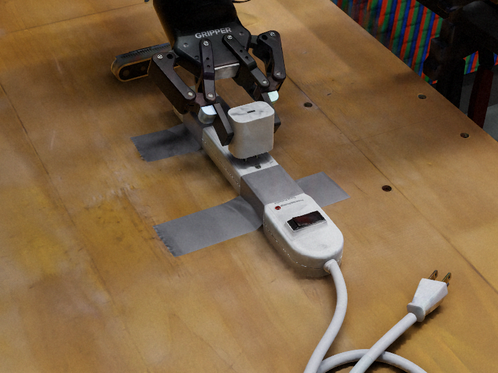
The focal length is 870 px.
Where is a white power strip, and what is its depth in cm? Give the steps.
Location: (327, 239)
Endpoints: (280, 254), (326, 215)
Size in the image = sqrt((326 - 280)^2 + (254 - 215)^2) = 60 px
Physical size ≈ 5.5 cm
Depth = focal length * physical size / size in the image = 870 * 5.5 / 60 = 79.8 cm
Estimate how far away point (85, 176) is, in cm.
86.1
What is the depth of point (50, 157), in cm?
88.3
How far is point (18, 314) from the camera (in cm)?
72.0
